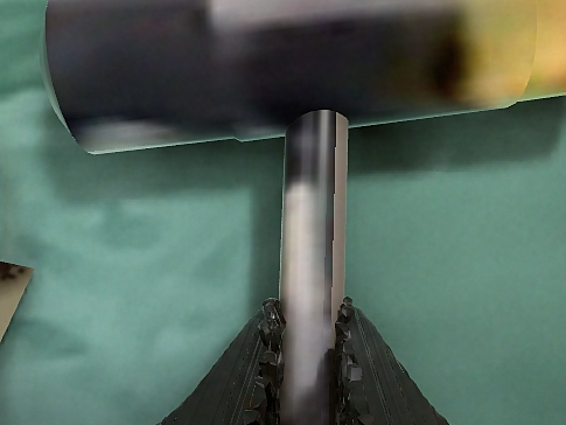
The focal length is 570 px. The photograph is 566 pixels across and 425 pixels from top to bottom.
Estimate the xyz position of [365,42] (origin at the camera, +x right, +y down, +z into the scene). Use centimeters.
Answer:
(1.2, -2.5, 8.2)

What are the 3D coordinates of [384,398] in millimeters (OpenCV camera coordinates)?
(11, 20, 65)

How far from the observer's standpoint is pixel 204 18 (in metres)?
0.082

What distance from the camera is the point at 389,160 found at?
0.370ft

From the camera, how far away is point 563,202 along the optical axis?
0.114 metres

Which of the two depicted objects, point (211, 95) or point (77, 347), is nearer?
point (211, 95)

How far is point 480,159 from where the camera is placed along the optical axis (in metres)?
0.116

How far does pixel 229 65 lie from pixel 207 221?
0.119 feet

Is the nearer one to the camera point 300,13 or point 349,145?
point 300,13

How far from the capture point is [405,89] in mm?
86

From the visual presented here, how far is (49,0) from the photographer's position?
85 millimetres

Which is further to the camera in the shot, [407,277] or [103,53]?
[407,277]

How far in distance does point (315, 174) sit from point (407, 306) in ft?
0.121

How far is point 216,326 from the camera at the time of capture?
0.107m

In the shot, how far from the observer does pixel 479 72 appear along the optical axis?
8.5 centimetres

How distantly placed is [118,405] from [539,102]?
4.06 inches

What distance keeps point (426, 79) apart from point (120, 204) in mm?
62

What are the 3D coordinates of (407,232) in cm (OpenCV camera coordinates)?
(2.4, 0.4, 11.1)

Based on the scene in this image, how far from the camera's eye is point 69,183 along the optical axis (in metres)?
0.112

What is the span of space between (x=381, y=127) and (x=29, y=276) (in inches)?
2.85
